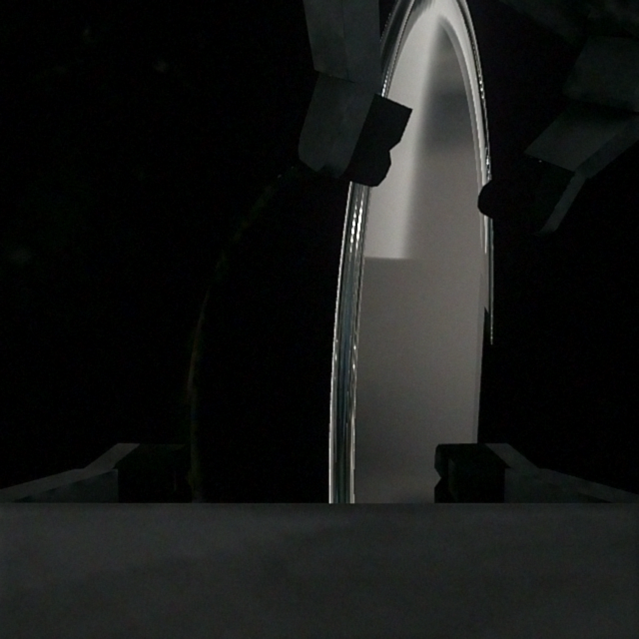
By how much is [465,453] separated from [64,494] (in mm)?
71

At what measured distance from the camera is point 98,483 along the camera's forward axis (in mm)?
81

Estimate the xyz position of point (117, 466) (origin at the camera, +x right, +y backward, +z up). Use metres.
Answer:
(-0.037, -0.085, -0.027)

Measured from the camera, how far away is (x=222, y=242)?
0.188 meters

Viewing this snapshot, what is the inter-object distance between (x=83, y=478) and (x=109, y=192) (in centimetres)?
10.1

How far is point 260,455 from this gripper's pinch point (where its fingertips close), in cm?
10.4

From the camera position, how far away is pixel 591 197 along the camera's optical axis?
37.2 centimetres

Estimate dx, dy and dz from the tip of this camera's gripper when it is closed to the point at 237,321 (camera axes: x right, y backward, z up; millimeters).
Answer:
(-32, -89, 33)

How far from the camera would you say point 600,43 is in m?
0.118

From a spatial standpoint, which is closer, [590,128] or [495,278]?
[590,128]

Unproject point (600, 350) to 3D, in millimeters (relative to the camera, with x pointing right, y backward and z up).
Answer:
(245, -410, -27)

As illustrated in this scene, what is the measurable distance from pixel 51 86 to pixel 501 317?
427 millimetres

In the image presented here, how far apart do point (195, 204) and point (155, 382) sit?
2.67 inches

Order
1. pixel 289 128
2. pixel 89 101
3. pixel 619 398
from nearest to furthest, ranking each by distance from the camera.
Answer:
pixel 89 101 < pixel 289 128 < pixel 619 398

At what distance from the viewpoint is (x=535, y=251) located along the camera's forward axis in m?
0.444

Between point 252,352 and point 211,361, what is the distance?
26 millimetres

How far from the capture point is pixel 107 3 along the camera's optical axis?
0.473 feet

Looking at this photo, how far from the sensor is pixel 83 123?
0.470ft

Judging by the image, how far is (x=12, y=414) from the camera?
0.412 ft

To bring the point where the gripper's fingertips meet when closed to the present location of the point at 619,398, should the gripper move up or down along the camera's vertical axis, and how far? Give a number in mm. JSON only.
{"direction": "down", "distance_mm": 30}

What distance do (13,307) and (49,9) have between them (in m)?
0.080

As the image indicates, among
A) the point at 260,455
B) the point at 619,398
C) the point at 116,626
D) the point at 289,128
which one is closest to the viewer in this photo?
the point at 116,626

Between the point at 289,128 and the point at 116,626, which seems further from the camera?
the point at 289,128

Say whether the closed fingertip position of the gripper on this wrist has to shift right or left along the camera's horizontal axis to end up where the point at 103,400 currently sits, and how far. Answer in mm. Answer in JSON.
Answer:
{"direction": "left", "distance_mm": 66}

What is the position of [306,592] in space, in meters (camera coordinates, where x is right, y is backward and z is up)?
(-0.001, -0.036, -0.021)

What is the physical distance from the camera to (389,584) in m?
0.036
